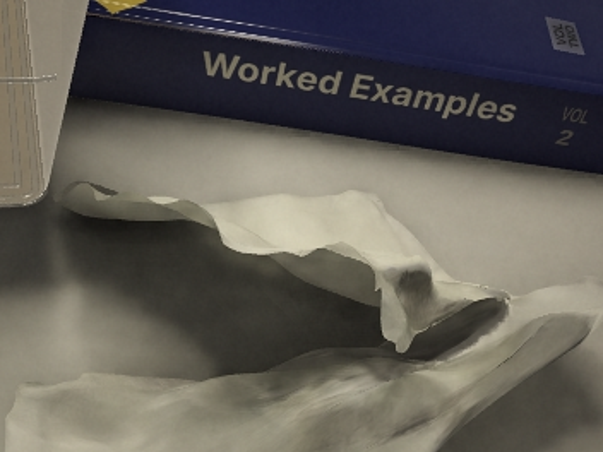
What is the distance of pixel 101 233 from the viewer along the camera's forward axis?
0.297 metres

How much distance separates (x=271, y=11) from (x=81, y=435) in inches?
7.72

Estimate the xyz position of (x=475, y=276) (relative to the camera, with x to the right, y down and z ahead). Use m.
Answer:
(0.065, 0.019, 0.321)

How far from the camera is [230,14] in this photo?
1.102 feet

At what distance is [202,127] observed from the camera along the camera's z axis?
35.0 cm

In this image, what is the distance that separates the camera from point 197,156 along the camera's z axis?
1.104ft

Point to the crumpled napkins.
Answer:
[381,274]

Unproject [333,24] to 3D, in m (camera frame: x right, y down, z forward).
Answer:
(0.013, -0.081, 0.345)

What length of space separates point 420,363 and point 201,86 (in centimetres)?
16.4

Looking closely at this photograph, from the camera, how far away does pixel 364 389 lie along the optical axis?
21.5cm

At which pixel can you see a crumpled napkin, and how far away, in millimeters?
(338,432), 213 millimeters

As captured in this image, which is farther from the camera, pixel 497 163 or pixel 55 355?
pixel 497 163

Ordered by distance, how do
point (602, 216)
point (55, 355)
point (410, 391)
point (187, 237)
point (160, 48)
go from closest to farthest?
point (410, 391)
point (55, 355)
point (187, 237)
point (160, 48)
point (602, 216)

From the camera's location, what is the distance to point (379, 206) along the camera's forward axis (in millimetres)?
332

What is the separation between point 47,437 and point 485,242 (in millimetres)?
193

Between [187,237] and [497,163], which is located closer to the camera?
[187,237]

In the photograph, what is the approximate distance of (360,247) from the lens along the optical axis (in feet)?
1.019

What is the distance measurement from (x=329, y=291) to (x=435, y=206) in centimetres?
7.0

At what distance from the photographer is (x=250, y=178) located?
33.4cm
